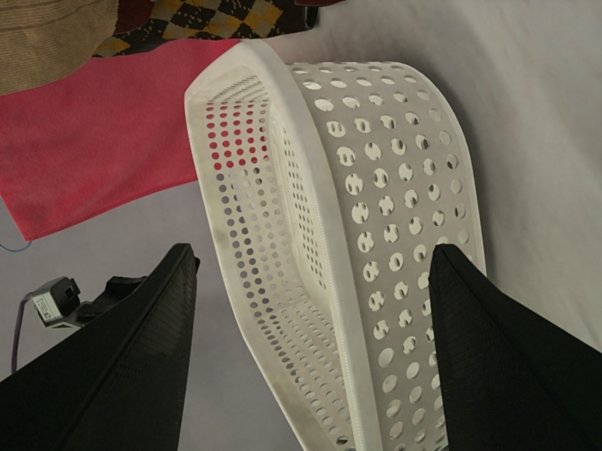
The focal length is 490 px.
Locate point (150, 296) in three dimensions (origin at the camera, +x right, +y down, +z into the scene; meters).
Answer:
(-0.029, 0.014, 0.095)

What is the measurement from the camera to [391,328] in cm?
19.4

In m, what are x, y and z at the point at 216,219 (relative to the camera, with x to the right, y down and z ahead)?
(-0.087, -0.006, 0.505)

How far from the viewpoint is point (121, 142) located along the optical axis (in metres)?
0.56

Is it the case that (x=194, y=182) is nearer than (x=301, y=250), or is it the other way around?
(x=301, y=250)

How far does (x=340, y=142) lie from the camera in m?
0.18

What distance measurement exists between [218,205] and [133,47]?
0.558ft

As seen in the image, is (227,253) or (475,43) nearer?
(475,43)

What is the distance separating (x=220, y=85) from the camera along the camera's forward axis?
313 mm

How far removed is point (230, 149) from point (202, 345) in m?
0.40

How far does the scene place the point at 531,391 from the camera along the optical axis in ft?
0.24

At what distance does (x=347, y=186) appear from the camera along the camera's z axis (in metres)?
0.35

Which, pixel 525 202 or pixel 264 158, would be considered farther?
pixel 264 158

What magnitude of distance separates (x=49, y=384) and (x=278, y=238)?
0.45m

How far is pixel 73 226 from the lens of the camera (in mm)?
811

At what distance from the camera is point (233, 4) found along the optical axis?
1.221 ft

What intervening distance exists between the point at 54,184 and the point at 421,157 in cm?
47.0
